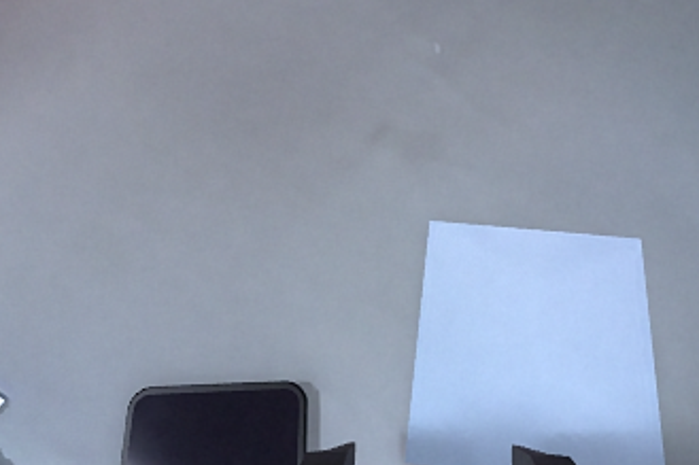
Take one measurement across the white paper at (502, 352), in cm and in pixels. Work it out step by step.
Real size ≈ 10.0 cm
Edges: (416, 344), (654, 368)
Size in the image = √((654 − 416)² + (368 − 344)²) = 239 px
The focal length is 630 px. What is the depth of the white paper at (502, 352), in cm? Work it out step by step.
Depth = focal length × real size ÷ size in the image = 630 × 10.0 ÷ 239 = 26.4 cm
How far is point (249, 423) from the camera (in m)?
0.244
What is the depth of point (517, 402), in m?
0.257
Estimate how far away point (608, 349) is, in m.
0.267
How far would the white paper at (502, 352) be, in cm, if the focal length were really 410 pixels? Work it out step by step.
Depth = focal length × real size ÷ size in the image = 410 × 10.0 ÷ 239 = 17.2 cm
